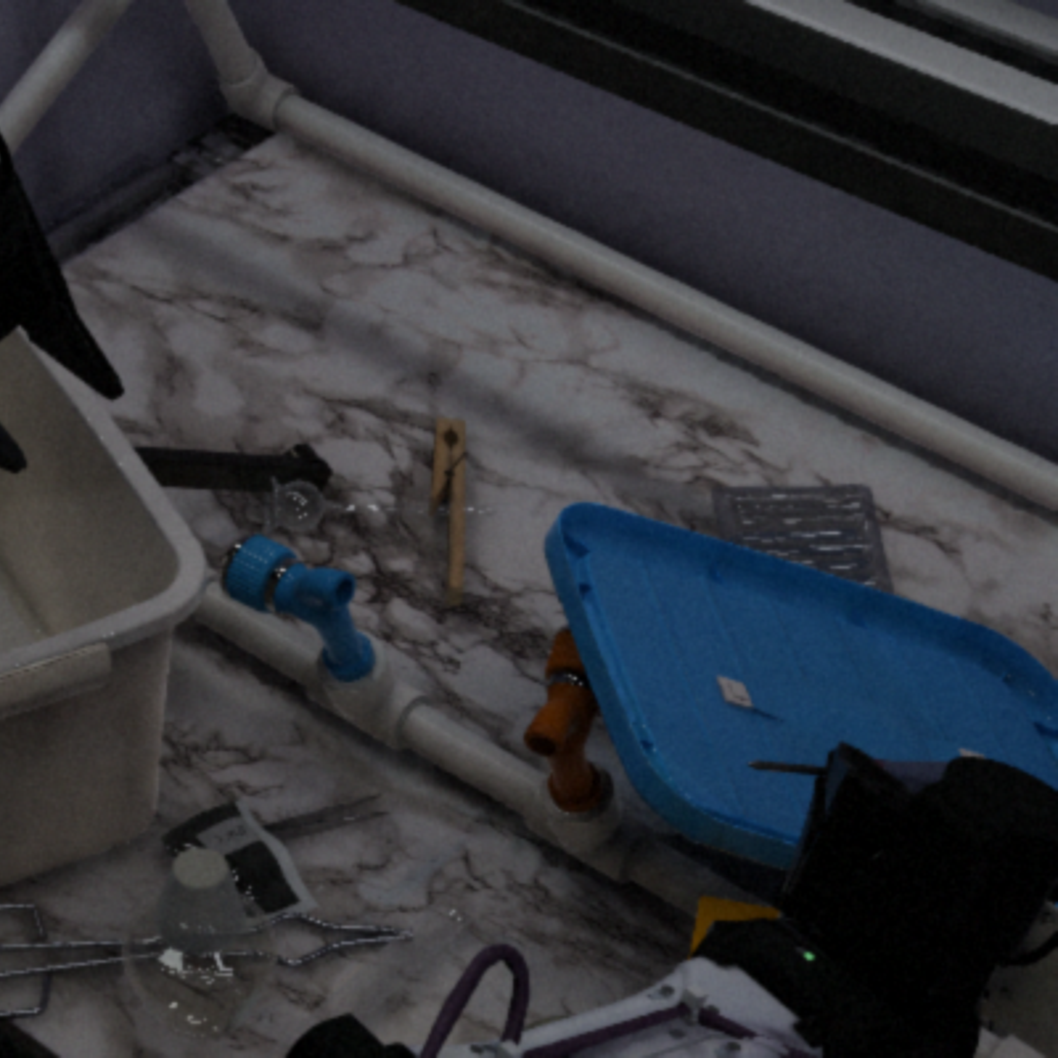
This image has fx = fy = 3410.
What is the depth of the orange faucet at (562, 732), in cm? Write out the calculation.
True span ~ 9.6 cm
Endpoints: (558, 627), (565, 811)
Span in pixels = sqrt((565 - 558)**2 + (811 - 627)**2) = 184 px
Depth = focal length * true span / span in pixels = 3410 * 9.6 / 184 = 177.9 cm
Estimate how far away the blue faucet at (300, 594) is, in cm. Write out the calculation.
True span ~ 9.8 cm
Endpoints: (235, 545), (375, 650)
Span in pixels = sqrt((375 - 235)**2 + (650 - 545)**2) = 175 px
Depth = focal length * true span / span in pixels = 3410 * 9.8 / 175 = 191.0 cm
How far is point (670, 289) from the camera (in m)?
2.135
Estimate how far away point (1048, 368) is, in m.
1.997
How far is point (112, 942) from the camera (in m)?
1.745
